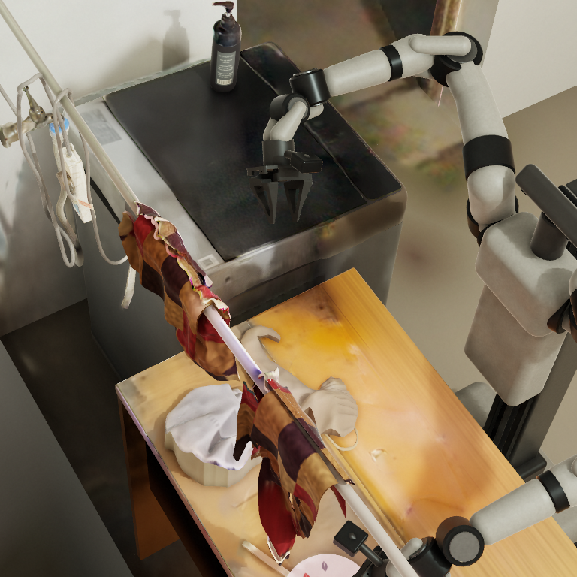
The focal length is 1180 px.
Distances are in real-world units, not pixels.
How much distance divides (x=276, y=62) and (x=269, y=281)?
1.884 feet

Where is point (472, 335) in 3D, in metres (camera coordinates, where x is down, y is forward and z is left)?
(0.093, 2.339, -0.367)

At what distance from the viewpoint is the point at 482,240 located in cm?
210.5

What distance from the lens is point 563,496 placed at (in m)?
1.763

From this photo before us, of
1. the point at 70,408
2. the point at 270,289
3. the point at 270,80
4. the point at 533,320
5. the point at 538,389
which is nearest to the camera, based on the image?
the point at 533,320

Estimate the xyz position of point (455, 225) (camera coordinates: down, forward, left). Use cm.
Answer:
(-19.3, 358.2, -50.9)

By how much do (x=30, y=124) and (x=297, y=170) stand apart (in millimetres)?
528

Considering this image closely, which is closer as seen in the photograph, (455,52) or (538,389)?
(455,52)

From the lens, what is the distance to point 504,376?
2294mm

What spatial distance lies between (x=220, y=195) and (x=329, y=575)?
835mm

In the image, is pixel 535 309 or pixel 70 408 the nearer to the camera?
pixel 535 309

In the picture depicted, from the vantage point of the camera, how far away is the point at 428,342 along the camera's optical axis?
3.321 meters

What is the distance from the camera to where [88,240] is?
2.826 m

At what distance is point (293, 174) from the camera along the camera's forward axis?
2.067m

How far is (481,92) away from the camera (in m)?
2.107

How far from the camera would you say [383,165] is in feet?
8.415

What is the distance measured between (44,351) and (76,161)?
1204 mm
